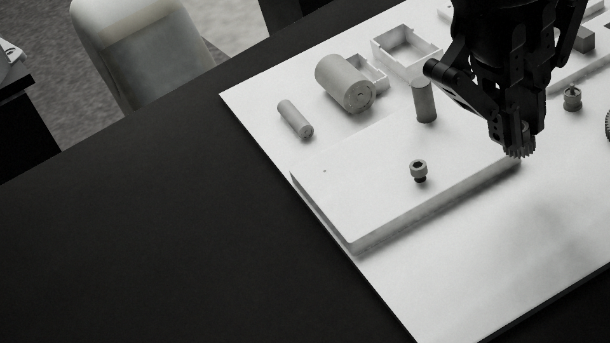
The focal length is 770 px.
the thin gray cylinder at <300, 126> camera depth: 659 mm
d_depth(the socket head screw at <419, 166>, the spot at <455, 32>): 111 mm
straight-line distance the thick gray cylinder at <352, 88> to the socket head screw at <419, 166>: 117 mm
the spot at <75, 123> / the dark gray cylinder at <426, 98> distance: 1870 mm
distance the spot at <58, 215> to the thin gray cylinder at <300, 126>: 233 mm
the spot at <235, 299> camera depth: 559 mm
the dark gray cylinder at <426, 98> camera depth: 604 mm
